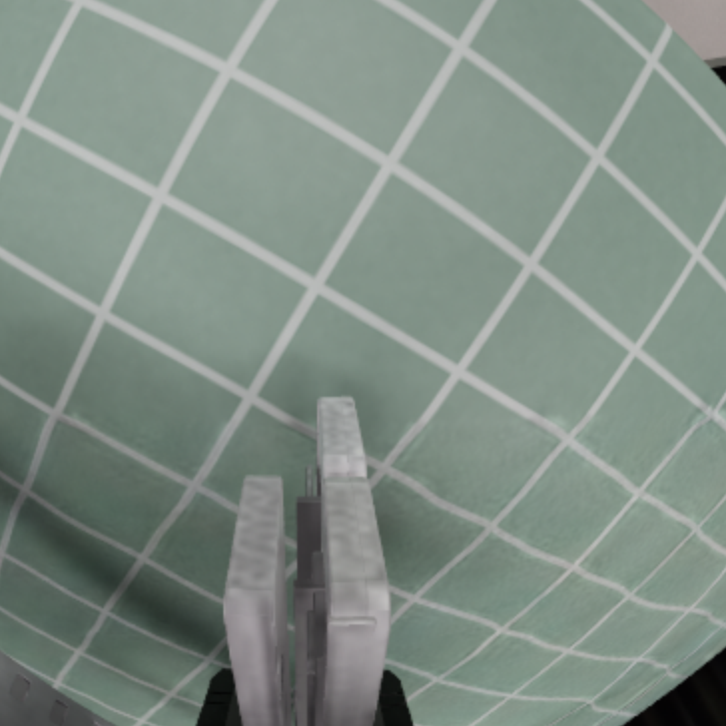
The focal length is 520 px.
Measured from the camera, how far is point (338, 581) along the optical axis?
5.7 cm

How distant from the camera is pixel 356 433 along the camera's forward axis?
0.089 meters

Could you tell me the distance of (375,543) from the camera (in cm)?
6.3

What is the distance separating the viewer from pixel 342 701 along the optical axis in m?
0.059

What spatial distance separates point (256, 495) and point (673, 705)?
0.586 m

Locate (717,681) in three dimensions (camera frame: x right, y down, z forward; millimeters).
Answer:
(350, 310, 364)

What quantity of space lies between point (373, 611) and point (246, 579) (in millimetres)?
15

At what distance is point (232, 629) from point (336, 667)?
1.4 centimetres

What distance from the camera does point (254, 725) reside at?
2.40 inches

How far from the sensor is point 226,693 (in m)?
0.102

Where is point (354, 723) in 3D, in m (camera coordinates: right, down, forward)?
(0.000, 0.051, 0.062)

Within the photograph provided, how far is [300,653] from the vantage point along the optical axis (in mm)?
79

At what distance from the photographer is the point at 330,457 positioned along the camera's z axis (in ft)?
0.270

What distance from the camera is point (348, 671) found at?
0.185 ft

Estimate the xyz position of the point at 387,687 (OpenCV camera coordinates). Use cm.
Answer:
(0.8, 7.7, 10.8)
